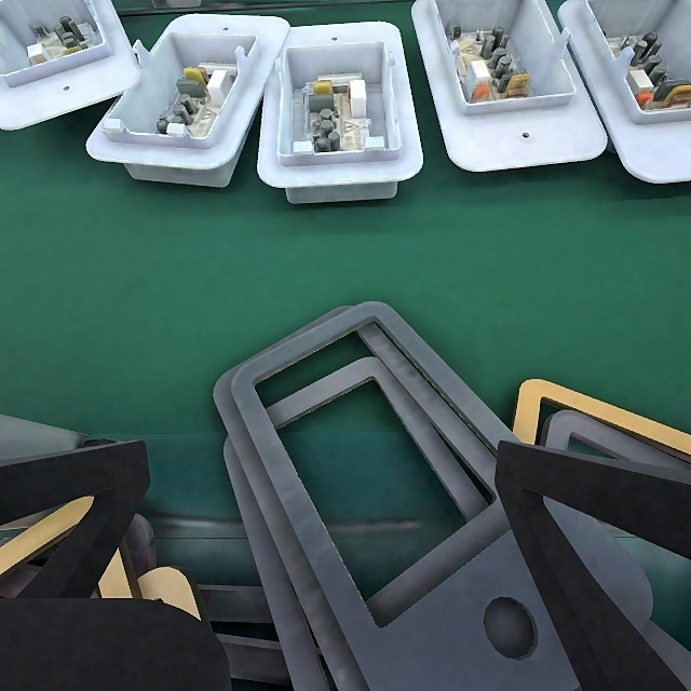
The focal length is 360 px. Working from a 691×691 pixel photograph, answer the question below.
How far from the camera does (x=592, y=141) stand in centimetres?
23.2

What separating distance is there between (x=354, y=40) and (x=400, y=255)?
0.606ft

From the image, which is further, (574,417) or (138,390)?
(138,390)

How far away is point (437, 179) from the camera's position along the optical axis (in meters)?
0.256

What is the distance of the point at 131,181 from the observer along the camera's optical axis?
0.267m

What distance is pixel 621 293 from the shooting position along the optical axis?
8.57 inches

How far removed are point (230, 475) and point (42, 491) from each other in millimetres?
112

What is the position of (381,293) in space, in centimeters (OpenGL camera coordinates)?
(2.2, 3.2, -22.4)

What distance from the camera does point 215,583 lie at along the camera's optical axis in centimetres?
16.7

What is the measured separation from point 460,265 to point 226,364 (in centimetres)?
15.6

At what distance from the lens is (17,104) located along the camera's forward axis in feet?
0.807

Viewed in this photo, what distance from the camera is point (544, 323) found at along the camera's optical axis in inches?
8.35

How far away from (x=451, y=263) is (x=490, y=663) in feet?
0.630

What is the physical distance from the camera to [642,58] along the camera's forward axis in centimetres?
27.8

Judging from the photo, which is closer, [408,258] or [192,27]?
[408,258]

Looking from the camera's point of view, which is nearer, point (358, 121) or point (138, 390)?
point (138, 390)

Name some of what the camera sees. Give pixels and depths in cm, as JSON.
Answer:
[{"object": "grey gasket", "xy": [335, 387], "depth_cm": 19.1}, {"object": "white housing", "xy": [175, 143], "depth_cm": 22.9}]

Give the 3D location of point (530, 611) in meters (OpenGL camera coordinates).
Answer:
(0.062, -0.088, -0.121)
